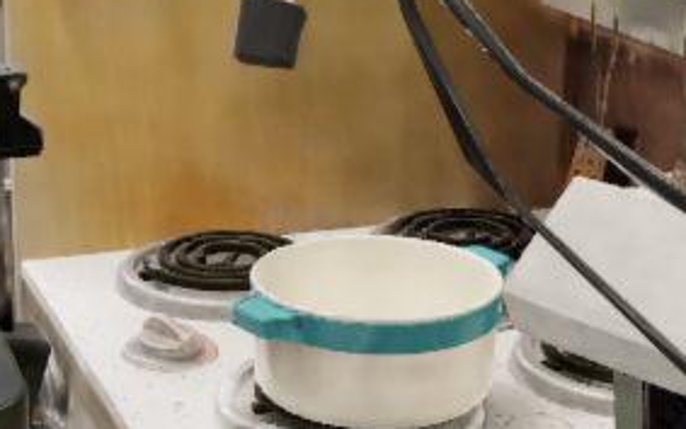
**Question:** Given the point at (352, 124) and the stove knob at pixel (168, 330), return the one farther from the camera. Answer in JSON.
**Answer:** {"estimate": "point at (352, 124)"}

**Question:** I'm checking: the point at (345, 153) further than 58 cm from the camera? Answer in JSON.
**Answer:** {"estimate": true}

**Question:** How far does the camera sit from the point at (119, 15)? Report lengths in cm. Answer in JSON.
**Answer:** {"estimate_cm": 107.0}

**Question:** With the point at (517, 340) as zero, what's the depth of the point at (558, 170)? Report lengths in cm. Answer in JSON.
**Answer:** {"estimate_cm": 26.7}

**Question:** delta depth the point at (76, 136) vs the point at (638, 204)? Report lengths in cm. Answer in JSON.
**Answer:** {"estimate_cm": 66.3}

